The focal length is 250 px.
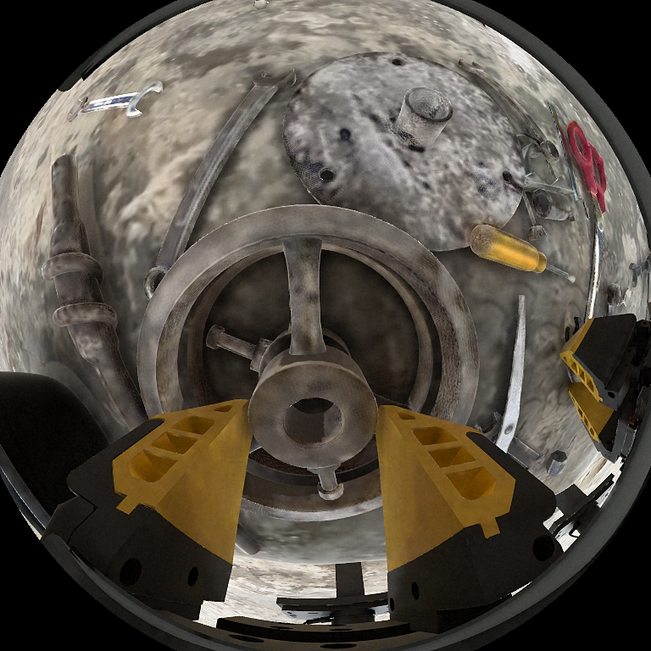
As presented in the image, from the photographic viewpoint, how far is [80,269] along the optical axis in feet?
0.311

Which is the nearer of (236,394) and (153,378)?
(153,378)

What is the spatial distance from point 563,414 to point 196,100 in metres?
0.401

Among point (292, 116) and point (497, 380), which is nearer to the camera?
point (292, 116)

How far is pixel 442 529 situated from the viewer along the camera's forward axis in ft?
0.110

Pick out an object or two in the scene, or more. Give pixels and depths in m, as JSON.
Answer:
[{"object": "red-handled scissors", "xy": [595, 283], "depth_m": 0.120}, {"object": "grey round disc", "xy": [347, 119], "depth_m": 0.105}, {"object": "grey wrench", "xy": [245, 111], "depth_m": 0.103}, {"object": "rusty metal rod", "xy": [83, 297], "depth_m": 0.097}, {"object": "spoked wheel", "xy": [320, 375], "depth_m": 0.078}, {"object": "yellow screwdriver", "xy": [518, 249], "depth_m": 0.102}]

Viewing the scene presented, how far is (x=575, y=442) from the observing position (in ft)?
0.512

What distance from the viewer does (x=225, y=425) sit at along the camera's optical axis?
64 millimetres

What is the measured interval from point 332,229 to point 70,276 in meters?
0.158

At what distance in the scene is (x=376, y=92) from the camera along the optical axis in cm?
10.0

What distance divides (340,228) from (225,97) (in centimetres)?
14.2

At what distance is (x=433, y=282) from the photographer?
0.272 ft

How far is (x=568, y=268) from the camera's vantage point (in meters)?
0.123

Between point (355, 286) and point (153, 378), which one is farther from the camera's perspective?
point (355, 286)

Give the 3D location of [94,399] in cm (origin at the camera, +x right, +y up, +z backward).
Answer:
(-20.0, -6.4, -14.0)

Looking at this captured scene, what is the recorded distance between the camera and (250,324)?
0.420ft

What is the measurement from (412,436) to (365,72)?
19.7 centimetres

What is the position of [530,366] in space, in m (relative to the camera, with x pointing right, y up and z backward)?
(0.152, -0.031, -0.137)
